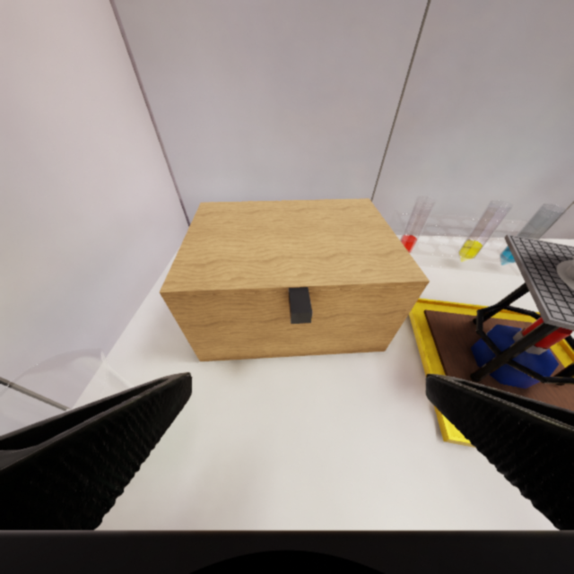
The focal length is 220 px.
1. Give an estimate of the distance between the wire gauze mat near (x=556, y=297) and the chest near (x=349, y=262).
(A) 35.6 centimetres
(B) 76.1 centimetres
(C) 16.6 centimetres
(C) 16.6 centimetres
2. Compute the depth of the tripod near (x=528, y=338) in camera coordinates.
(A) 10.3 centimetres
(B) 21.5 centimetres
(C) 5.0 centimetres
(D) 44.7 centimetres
(B) 21.5 centimetres
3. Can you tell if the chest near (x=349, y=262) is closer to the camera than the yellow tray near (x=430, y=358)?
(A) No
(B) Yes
(B) Yes
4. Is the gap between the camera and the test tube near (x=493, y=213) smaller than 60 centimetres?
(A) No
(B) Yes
(B) Yes
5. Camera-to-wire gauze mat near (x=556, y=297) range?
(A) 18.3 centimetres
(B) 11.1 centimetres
(A) 18.3 centimetres
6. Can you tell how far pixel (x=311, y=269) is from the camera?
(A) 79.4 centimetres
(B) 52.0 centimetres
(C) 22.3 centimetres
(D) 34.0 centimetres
(C) 22.3 centimetres
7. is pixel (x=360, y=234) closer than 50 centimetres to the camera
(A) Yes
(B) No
(A) Yes
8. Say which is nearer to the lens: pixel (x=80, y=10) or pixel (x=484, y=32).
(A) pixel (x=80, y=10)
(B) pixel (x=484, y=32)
(A) pixel (x=80, y=10)
